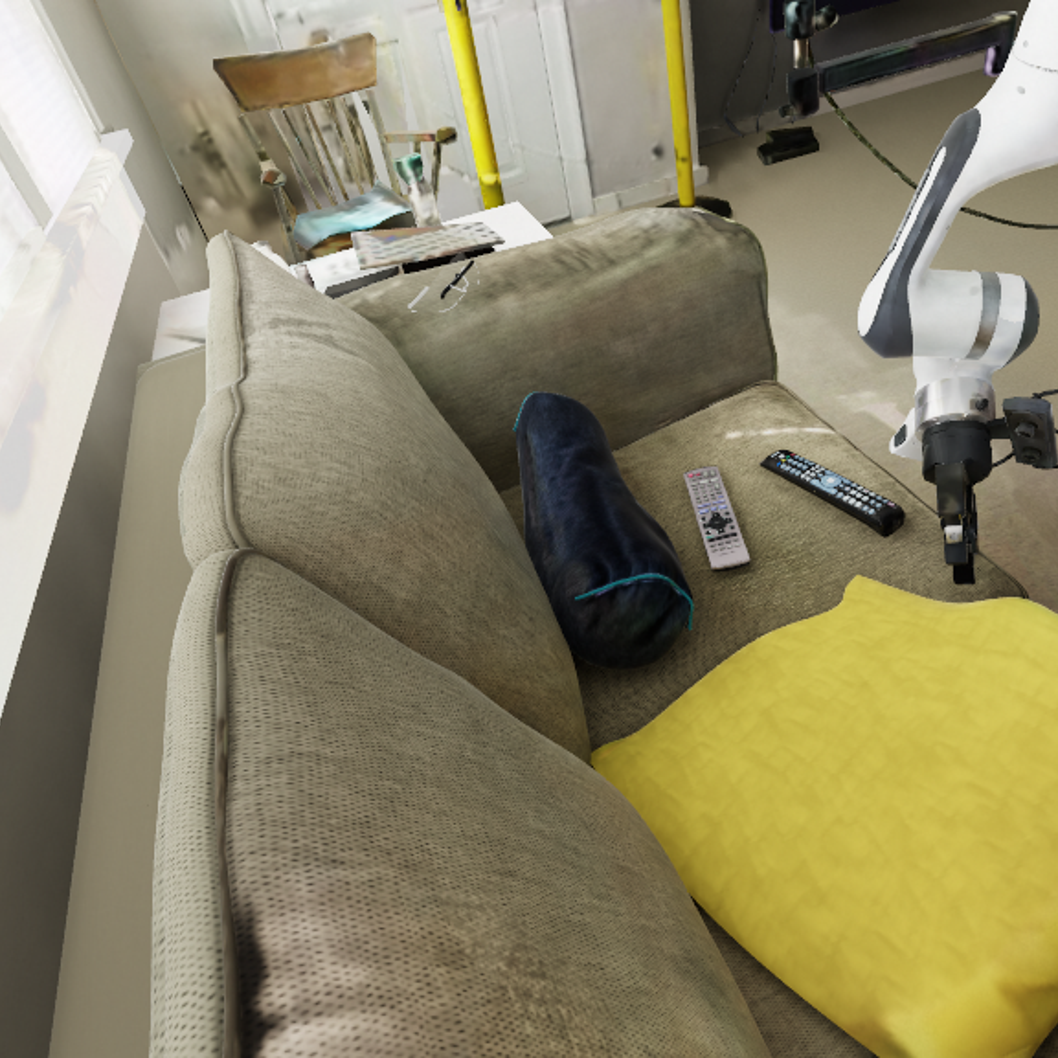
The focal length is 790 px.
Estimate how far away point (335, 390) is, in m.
0.781
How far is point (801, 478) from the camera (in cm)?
106.6
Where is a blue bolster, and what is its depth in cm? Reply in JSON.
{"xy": [581, 485], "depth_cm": 97.4}
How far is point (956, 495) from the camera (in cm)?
83.6
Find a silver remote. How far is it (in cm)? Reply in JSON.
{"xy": [709, 500], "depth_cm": 108.0}
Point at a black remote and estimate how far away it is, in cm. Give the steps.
Position in the image: (832, 487)
Opposite edges: (773, 453), (901, 527)
Apparent size = √((901 − 773)² + (527 − 453)²) = 148 px
True size ≈ 20.6 cm
Depth = focal length × true size ÷ apparent size = 790 × 20.6 ÷ 148 = 110.0 cm
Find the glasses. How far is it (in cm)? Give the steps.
Position in the image: (449, 287)
Opposite edges: (425, 312), (473, 263)
Apparent size = √((473 − 425)² + (312 − 263)²) = 69 px
True size ≈ 10.4 cm
Depth = focal length × true size ÷ apparent size = 790 × 10.4 ÷ 69 = 119.1 cm
